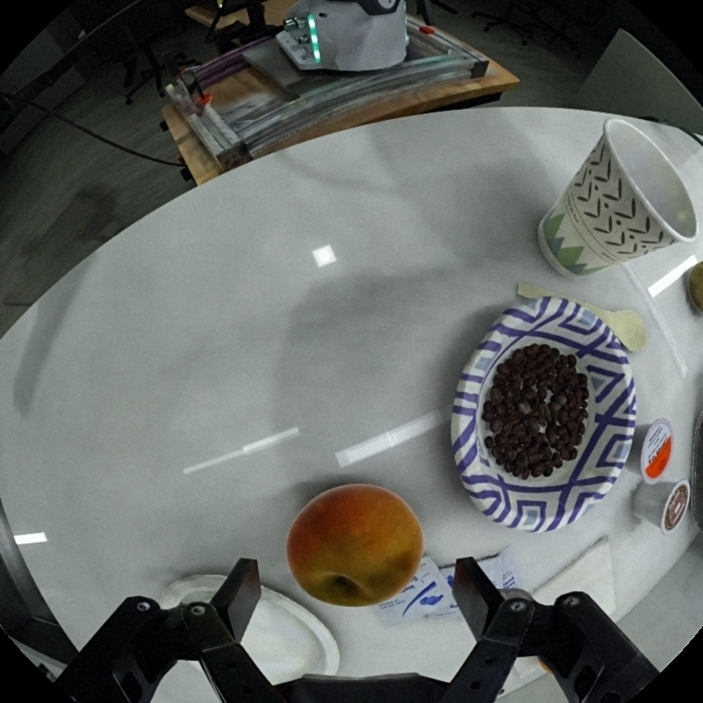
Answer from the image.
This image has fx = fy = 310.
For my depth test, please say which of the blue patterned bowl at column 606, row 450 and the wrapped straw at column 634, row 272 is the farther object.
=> The wrapped straw.
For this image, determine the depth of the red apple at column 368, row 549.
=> 11.9cm.
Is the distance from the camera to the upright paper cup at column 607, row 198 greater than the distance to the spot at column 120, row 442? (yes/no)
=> No.
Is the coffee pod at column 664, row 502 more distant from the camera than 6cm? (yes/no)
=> Yes.
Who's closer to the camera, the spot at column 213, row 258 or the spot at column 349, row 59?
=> The spot at column 213, row 258.
